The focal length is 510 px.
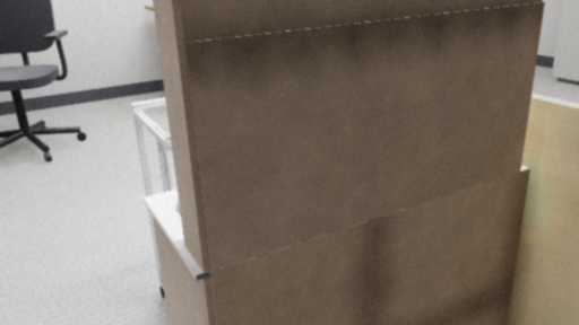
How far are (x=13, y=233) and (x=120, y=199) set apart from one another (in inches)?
18.85

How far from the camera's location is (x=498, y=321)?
3.514 feet

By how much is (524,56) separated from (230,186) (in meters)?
0.544

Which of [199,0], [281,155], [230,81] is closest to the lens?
[199,0]

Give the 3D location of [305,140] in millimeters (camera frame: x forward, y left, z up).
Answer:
(690, -22, 30)

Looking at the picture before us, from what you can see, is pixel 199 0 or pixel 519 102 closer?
pixel 199 0

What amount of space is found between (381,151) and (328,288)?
0.747 feet

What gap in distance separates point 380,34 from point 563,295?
642 mm

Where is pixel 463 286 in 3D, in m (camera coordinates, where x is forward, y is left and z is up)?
(0.971, -0.328, -0.234)

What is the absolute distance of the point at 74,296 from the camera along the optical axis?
177.4 centimetres

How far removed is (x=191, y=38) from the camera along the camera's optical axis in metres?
0.574

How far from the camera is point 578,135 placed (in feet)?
2.848

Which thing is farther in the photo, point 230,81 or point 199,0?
point 230,81

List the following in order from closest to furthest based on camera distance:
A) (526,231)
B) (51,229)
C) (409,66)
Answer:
(409,66), (526,231), (51,229)

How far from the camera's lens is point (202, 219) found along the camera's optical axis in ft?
2.147

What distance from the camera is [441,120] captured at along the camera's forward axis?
80.3 cm

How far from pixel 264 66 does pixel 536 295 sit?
0.765m

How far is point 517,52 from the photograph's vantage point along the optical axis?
0.839m

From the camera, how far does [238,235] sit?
685 mm

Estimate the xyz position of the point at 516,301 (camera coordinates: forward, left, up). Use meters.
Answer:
(1.080, -0.476, -0.293)

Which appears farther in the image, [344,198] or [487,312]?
[487,312]

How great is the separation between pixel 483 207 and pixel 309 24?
0.500 metres

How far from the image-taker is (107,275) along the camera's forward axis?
1881 mm
